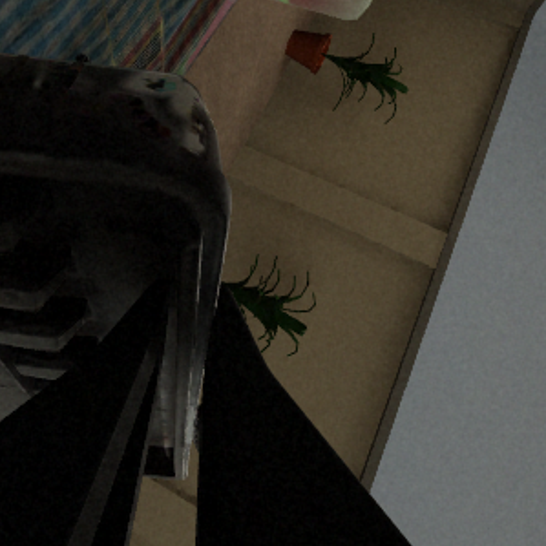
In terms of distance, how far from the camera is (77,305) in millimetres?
115

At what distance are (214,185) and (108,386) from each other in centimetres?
2.9

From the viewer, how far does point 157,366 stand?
0.103 m

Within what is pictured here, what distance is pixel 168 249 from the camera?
0.096 metres

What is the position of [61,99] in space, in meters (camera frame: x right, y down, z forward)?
(-0.027, -0.022, 0.060)

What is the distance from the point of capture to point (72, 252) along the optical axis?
3.86 inches

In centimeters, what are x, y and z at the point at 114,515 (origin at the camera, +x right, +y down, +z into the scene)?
(-2.6, 3.7, 9.1)

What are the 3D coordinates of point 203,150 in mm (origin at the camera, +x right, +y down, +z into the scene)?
(-9, -15, 63)

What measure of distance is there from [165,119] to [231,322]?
0.041m

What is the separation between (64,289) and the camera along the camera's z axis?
11.3cm

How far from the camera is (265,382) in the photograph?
76 millimetres

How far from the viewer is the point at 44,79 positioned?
63 mm

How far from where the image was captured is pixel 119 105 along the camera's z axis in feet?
0.203

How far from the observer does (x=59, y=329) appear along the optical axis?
11.5cm

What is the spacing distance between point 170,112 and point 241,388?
0.037 m
